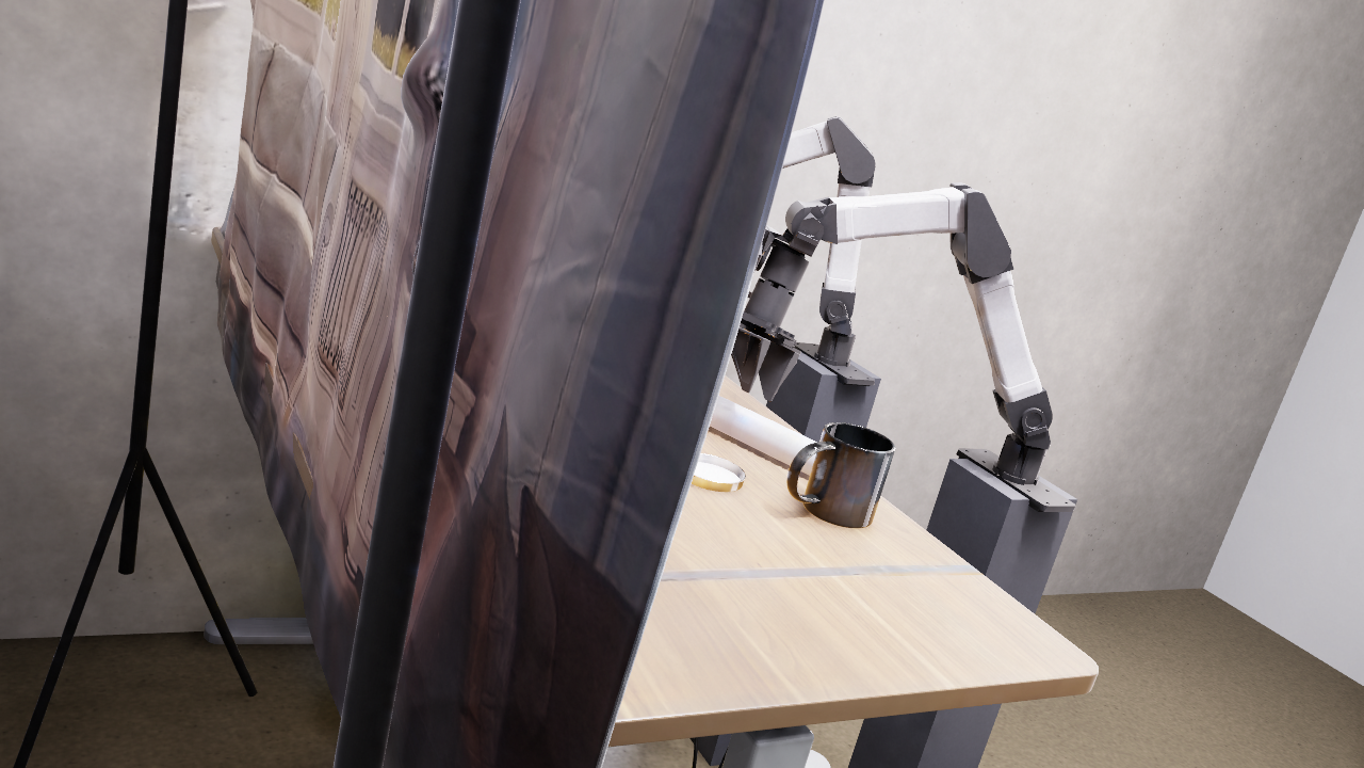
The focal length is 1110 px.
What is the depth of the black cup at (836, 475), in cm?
147.3
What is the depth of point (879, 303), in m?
2.772
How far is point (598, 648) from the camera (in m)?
0.612
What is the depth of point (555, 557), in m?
0.634
